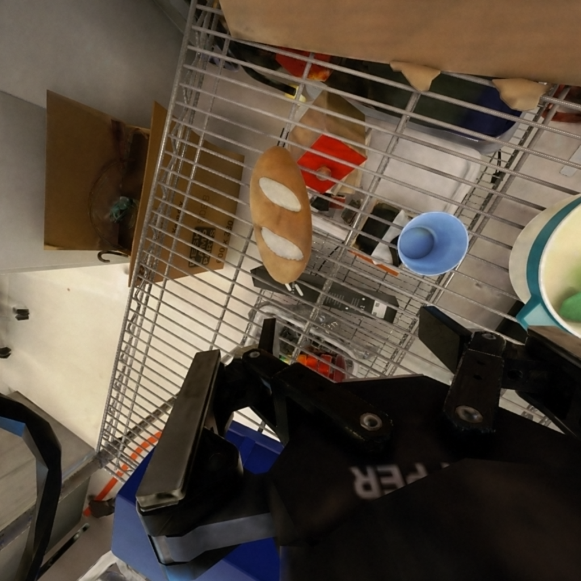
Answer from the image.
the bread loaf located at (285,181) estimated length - 5.5 inches
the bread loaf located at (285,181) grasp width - 2.5 inches
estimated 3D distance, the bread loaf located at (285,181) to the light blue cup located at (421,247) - 6.1 inches
